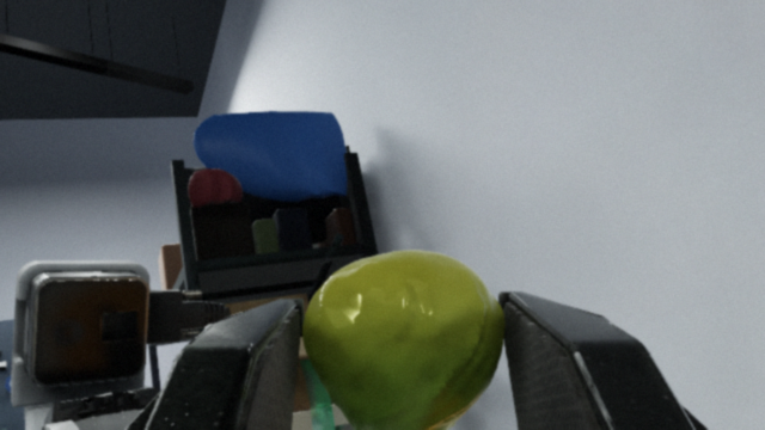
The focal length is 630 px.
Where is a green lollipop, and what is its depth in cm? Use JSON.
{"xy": [420, 362], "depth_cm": 7.3}
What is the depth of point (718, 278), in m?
0.832
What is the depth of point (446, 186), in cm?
145.6
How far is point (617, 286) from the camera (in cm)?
99.7
